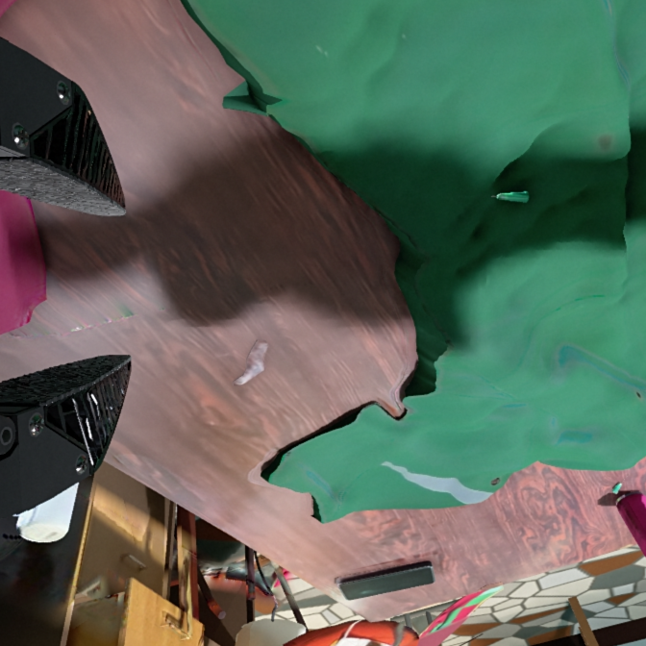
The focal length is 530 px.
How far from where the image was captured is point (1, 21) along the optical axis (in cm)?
27.4

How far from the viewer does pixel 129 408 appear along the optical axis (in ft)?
1.590

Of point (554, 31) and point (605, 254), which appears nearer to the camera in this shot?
point (554, 31)

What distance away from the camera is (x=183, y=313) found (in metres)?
0.419

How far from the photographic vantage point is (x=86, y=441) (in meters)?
0.149

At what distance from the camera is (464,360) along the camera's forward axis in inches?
17.59

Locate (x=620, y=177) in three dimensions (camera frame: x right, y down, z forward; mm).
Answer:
(197, -96, 362)

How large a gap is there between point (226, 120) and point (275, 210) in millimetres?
68

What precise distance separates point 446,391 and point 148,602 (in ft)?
3.582

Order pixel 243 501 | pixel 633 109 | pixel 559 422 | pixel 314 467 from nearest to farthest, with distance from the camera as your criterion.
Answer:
pixel 633 109
pixel 559 422
pixel 314 467
pixel 243 501

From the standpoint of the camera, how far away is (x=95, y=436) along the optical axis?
0.153m

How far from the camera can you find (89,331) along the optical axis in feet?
1.370

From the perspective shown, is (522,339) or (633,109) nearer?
(633,109)

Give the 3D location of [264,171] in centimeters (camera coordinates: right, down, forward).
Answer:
(-3.8, -9.8, 34.8)

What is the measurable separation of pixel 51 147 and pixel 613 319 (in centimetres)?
46.5

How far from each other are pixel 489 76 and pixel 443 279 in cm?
14.1

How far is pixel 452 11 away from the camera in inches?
11.16
